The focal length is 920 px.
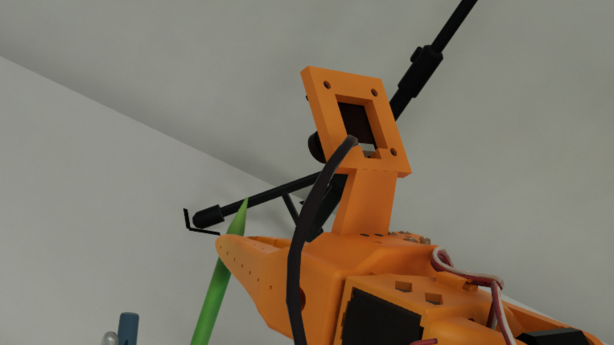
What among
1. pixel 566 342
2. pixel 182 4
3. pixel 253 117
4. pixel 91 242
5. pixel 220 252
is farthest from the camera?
pixel 253 117

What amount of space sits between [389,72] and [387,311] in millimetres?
531

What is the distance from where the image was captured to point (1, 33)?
0.80 metres

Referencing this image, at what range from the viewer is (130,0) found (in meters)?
0.78

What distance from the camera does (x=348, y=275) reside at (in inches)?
12.90

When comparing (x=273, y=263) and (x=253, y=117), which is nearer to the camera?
(x=273, y=263)

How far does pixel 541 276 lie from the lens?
3.074ft

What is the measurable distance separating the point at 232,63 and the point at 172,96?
0.07 metres

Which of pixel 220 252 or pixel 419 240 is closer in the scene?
pixel 419 240

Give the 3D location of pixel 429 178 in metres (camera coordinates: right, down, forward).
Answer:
(0.117, 0.006, 0.876)

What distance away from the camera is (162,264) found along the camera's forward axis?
0.71 metres

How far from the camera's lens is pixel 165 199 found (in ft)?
2.54

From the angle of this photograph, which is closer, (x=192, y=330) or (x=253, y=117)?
(x=192, y=330)

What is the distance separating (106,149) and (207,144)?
0.348ft

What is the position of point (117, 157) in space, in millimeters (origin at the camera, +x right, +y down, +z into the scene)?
(-161, -13, 786)

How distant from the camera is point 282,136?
2.797ft

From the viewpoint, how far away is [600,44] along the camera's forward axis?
31.51 inches

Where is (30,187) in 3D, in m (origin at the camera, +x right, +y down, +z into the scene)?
(-0.208, 0.011, 0.697)

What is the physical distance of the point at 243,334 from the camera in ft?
2.27

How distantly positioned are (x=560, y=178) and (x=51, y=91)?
1.564 feet

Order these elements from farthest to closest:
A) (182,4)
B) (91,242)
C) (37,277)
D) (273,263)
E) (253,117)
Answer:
(253,117) → (182,4) → (91,242) → (37,277) → (273,263)

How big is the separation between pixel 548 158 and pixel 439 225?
12.4 centimetres

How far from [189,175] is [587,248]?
405 mm
